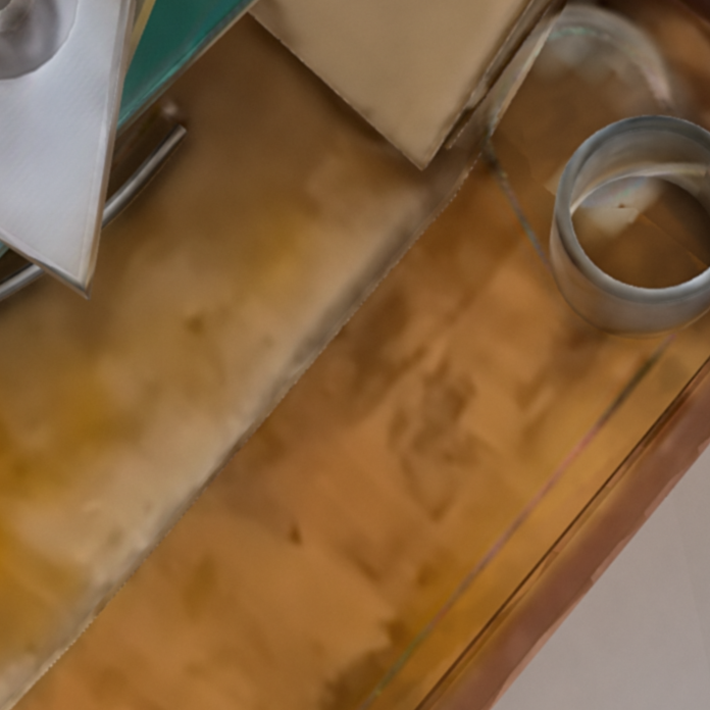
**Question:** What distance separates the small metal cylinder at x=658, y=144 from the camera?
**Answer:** approx. 809 millimeters

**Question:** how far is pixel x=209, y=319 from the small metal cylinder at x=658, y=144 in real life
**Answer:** approx. 167 millimeters

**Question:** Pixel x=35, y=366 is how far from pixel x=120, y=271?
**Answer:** approx. 45 millimeters

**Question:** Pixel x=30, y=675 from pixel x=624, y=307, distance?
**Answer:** approx. 238 millimeters

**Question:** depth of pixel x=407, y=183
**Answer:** approx. 840 millimeters

